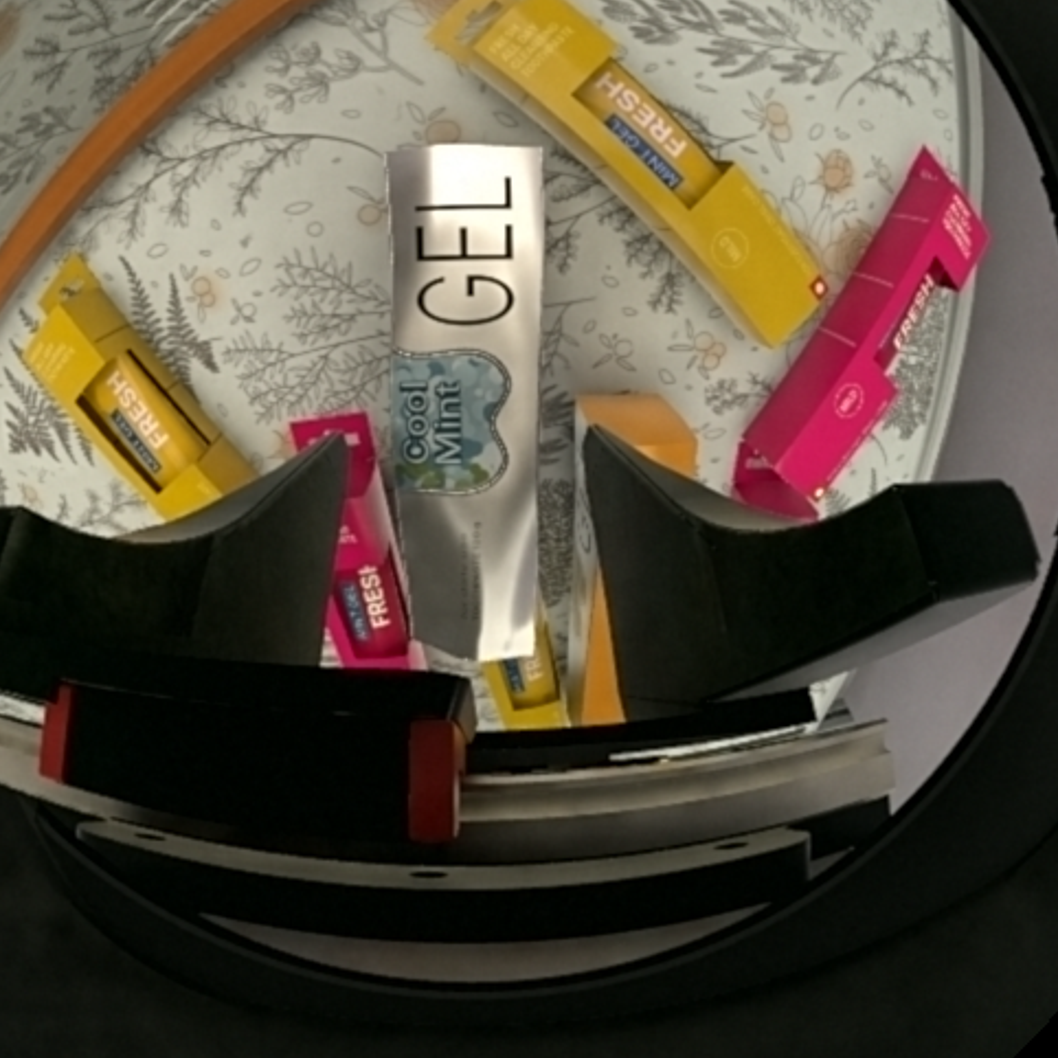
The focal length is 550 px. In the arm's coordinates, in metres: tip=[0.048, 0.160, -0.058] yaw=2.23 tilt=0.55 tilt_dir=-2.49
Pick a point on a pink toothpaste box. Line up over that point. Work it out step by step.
Pink toothpaste box: pixel (813, 411)
Spot straight below the gripper: (461, 379)
Gap right in the image ≈ 0.145 m
Gap up in the image ≈ -0.020 m
Image right, in the arm's axes = (cos(yaw), sin(yaw)) = (cos(2.23), sin(2.23)) = (-0.612, 0.790)
Image up, in the arm's axes = (-sin(yaw), cos(yaw)) = (-0.790, -0.612)
Move = gap right * image right + gap up * image up = 0.145 * (-0.612, 0.790) + (-0.020) * (-0.790, -0.612) = (-0.073, 0.127) m
Goal = tip + move = (0.048, 0.160) + (-0.073, 0.127) = (-0.025, 0.287) m
Distance to move = sqrt((-0.073)^2 + 0.127^2) = 0.146 m
Lined up to begin with (within 0.02 m)? 0.146 >= 0.02, so no
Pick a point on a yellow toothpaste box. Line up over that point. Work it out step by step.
Yellow toothpaste box: pixel (764, 275)
Spot straight below the gripper: (461, 379)
Gap right in the image ≈ 0.111 m
Gap up in the image ≈ 0.034 m
Image right, in the arm's axes = (cos(yaw), sin(yaw)) = (cos(2.23), sin(2.23)) = (-0.612, 0.790)
Image up, in the arm's axes = (-sin(yaw), cos(yaw)) = (-0.790, -0.612)
Move = gap right * image right + gap up * image up = 0.111 * (-0.612, 0.790) + 0.034 * (-0.790, -0.612) = (-0.095, 0.067) m
Goal = tip + move = (0.048, 0.160) + (-0.095, 0.067) = (-0.047, 0.227) m
Distance to move = sqrt((-0.095)^2 + 0.067^2) = 0.116 m
Lined up to begin with (within 0.02 m)? 0.116 >= 0.02, so no
